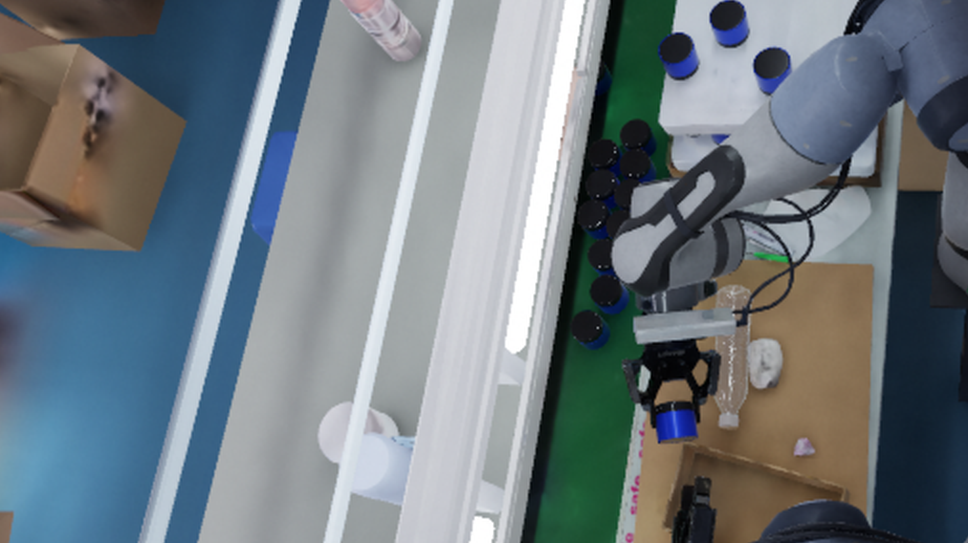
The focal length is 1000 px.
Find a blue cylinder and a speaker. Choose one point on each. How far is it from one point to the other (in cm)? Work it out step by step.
Blue cylinder: pixel (685, 54), depth: about 160.3 cm
Speaker: pixel (727, 14), depth: about 160.3 cm
Gap in the image plane: about 9.3 cm
Depth gap = 160.3 - 160.3 = 0.0 cm
Distance = sqrt(gap in the image plane^2 + depth gap^2) = sqrt(9.3^2 + 0.0^2) = 9.3 cm
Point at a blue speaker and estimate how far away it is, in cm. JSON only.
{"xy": [672, 417], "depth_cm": 142.3}
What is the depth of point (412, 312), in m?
1.375
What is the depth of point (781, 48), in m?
1.557
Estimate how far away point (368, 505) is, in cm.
131.1
